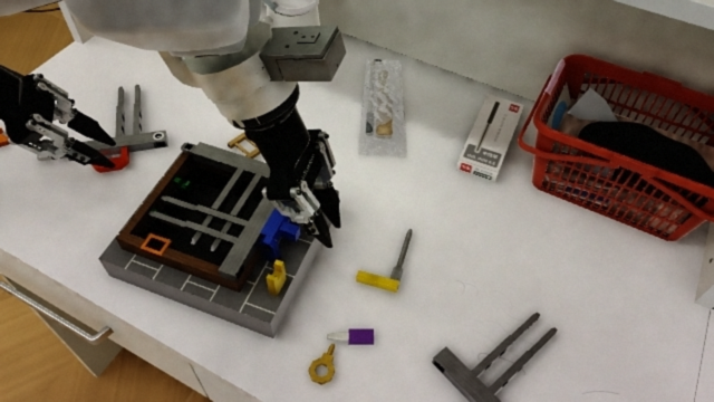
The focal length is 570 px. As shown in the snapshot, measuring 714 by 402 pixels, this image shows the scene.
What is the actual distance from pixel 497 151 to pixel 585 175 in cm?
12.1

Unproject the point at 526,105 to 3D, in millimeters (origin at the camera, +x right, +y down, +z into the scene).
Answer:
(258, -145, 870)

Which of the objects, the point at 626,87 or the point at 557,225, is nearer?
the point at 557,225

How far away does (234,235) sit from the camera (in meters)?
0.706

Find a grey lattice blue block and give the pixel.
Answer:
(264, 223)

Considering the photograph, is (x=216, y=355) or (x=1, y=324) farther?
(x=1, y=324)

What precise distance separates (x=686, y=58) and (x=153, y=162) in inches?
27.90

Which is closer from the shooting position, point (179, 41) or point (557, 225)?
point (179, 41)

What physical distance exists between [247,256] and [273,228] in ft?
0.144

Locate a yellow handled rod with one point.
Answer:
(397, 270)

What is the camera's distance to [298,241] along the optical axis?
661 mm

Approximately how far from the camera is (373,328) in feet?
2.084

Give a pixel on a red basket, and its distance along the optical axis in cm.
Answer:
(546,135), 67.8 cm

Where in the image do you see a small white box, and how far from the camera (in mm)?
(503, 123), 813 mm

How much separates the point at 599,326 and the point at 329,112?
0.466 m

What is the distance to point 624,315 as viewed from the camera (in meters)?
0.658

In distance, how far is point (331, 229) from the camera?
2.370 ft

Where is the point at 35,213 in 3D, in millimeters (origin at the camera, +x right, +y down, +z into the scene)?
(-409, 16, 726)

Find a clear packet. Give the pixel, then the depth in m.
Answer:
(376, 122), 0.819 m

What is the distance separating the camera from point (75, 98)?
85.6cm

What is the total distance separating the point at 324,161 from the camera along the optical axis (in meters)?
0.577

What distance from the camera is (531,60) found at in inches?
32.64
